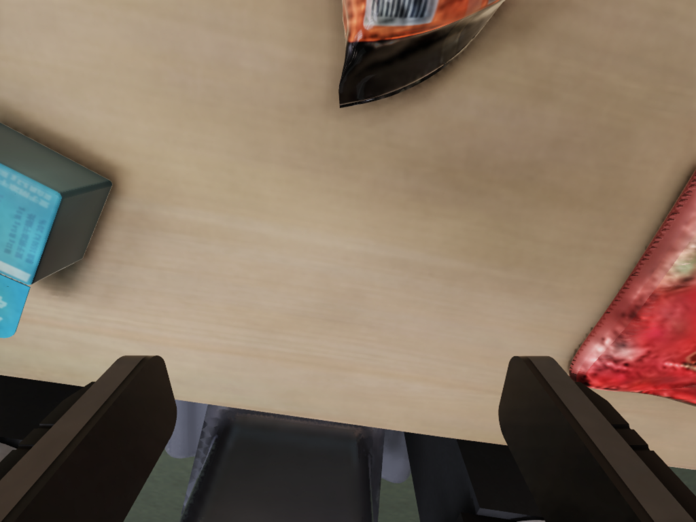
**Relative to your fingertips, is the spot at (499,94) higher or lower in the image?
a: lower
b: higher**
b

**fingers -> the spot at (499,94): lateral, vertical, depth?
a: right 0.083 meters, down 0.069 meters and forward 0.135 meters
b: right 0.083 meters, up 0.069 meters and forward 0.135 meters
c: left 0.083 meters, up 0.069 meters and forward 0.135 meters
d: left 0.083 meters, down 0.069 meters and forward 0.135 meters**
b

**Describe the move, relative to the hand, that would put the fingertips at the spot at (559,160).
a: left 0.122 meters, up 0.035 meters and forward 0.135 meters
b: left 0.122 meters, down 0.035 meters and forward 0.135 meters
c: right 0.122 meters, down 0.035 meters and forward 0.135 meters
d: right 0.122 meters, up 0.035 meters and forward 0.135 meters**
d

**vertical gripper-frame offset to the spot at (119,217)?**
Up 0.002 meters.

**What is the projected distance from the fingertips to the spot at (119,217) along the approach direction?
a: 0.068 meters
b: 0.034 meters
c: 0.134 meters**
c

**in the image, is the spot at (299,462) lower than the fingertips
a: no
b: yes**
b

